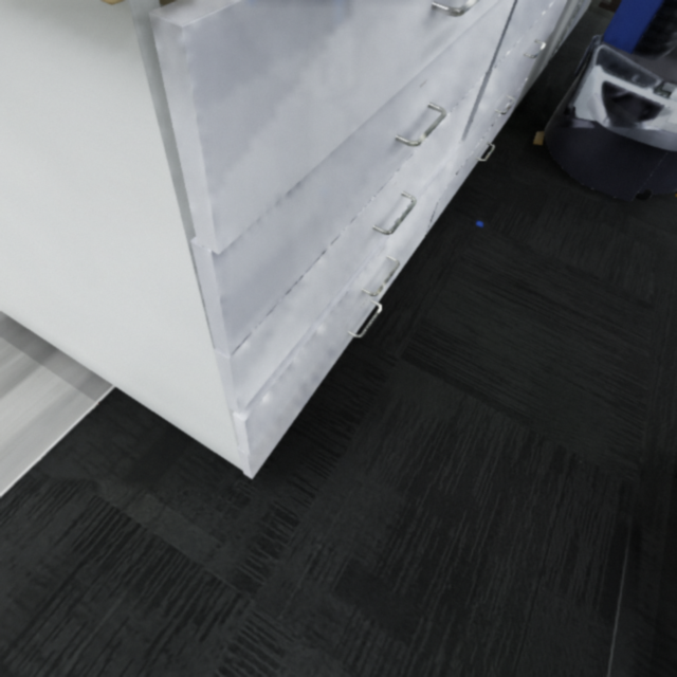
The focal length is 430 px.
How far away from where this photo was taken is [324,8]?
266 mm

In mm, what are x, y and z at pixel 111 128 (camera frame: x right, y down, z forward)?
(-138, -128, 263)

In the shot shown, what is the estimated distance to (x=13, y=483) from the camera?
81.0 cm

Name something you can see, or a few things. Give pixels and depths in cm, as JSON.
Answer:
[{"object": "counter drawer", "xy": [519, 53], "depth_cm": 99.6}]

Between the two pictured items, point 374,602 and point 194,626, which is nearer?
point 194,626

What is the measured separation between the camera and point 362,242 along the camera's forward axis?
638 mm

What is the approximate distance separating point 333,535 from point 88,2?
0.827 m

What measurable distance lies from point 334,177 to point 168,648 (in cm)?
77.0

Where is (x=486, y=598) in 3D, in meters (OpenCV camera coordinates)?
(0.271, 0.477, 0.795)

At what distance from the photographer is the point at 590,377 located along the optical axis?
1.096 meters

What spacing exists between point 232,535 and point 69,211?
644mm

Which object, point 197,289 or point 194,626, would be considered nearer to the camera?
point 197,289

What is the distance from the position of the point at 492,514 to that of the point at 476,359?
1.220 feet

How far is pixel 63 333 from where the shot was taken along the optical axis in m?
0.732

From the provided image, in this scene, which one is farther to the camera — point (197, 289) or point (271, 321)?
point (271, 321)

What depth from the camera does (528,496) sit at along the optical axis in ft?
2.979

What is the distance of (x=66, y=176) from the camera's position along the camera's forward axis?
336 millimetres

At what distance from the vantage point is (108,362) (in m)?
0.710
